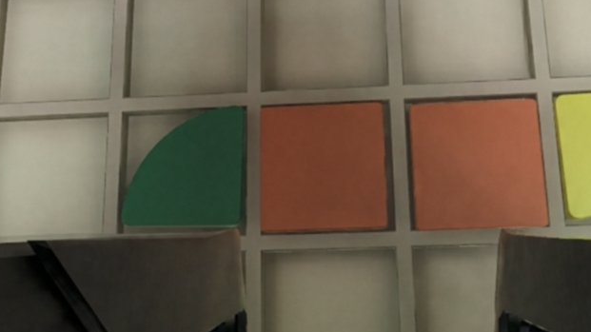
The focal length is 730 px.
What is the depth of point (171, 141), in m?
0.150
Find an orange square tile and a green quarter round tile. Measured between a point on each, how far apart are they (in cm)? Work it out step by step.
Orange square tile: pixel (454, 141), depth ≈ 14.5 cm
Green quarter round tile: pixel (213, 176), depth ≈ 14.8 cm
Offset in the image plane ≈ 4.9 cm
Depth offset = 14.8 - 14.5 = 0.3 cm
Total distance = √(offset in the image plane² + depth offset²) = √(4.9² + 0.3²) = 4.9 cm
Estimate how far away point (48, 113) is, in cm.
15.6
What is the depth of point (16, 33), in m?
0.165
